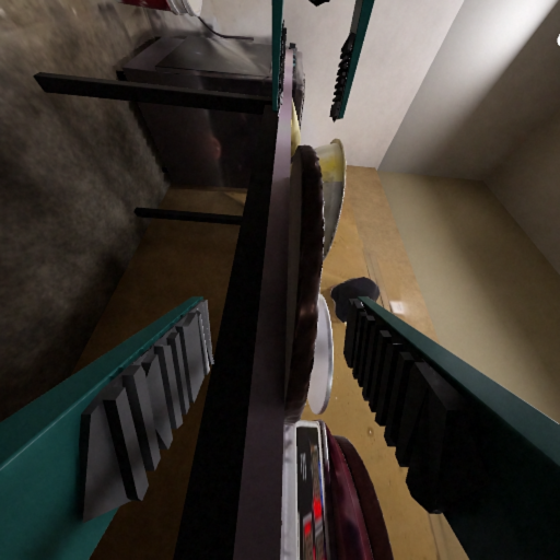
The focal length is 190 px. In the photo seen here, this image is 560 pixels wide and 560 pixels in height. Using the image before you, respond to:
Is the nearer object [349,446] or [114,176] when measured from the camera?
[349,446]

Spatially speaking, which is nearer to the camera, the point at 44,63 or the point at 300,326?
the point at 300,326

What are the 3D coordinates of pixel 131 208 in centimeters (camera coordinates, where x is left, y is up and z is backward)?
(81.4, 39.4, -104.1)

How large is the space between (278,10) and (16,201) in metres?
0.93

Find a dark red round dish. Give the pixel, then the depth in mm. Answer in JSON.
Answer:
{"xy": [343, 491], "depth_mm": 267}

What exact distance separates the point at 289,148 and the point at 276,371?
0.972 ft

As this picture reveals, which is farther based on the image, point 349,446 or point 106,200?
point 106,200

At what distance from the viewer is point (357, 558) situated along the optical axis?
0.728 feet

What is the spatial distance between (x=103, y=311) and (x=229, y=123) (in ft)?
3.75

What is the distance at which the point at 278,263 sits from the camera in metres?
0.17

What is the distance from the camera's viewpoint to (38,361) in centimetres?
66.6

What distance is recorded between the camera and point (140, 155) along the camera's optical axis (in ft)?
3.54

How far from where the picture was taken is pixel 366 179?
161.5 cm

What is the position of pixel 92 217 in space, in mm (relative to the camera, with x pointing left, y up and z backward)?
(814, 273, -823)

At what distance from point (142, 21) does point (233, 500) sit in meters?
1.95

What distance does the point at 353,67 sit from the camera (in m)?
0.14

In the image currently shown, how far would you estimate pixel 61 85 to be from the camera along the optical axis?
2.016ft

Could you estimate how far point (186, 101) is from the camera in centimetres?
63.4
